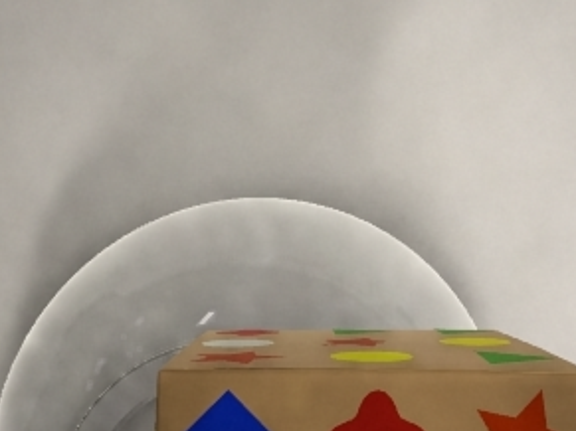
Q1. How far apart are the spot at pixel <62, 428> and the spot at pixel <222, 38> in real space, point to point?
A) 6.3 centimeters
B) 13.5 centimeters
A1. B

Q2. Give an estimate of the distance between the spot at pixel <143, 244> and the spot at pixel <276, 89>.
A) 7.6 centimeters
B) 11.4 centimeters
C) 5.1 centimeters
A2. A

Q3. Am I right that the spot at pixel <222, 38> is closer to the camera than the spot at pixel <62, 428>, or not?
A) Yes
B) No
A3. B

